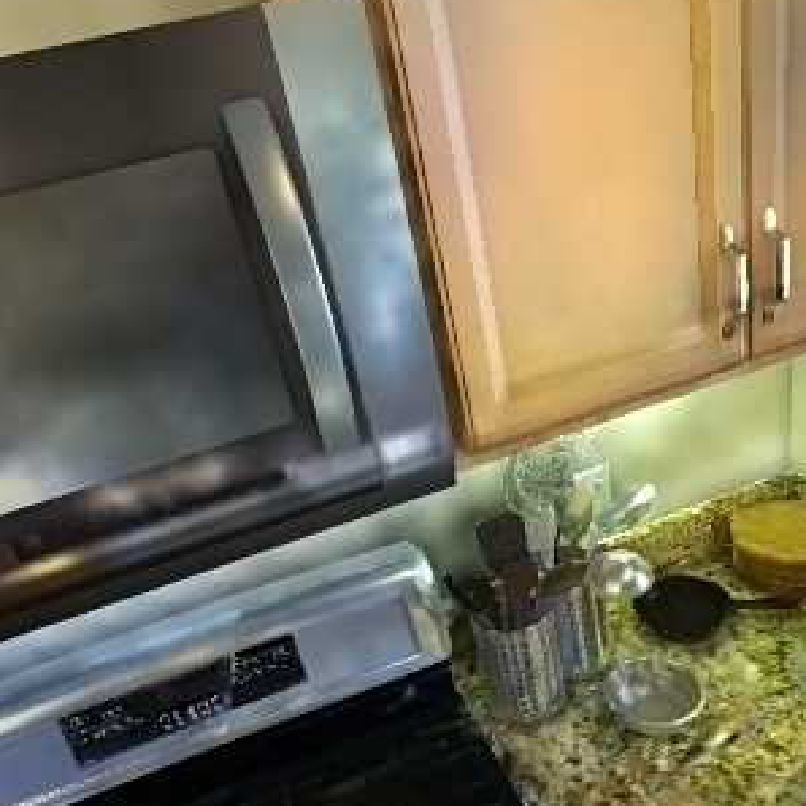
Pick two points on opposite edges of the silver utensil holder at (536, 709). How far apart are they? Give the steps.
Physical size ~ 11.5 cm
Opposite edges: (478, 660), (557, 648)
Size in pixels = sqrt((557 - 478)**2 + (660 - 648)**2) = 80 px
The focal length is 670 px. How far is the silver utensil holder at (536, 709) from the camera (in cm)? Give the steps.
Distance = focal length * physical size / size in pixels = 670 * 11.5 / 80 = 96.3 cm
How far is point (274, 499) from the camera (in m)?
0.602
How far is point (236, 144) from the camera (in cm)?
48.3
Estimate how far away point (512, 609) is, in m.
1.051
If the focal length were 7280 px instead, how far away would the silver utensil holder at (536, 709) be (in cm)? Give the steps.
Distance = focal length * physical size / size in pixels = 7280 * 11.5 / 80 = 1046.5 cm
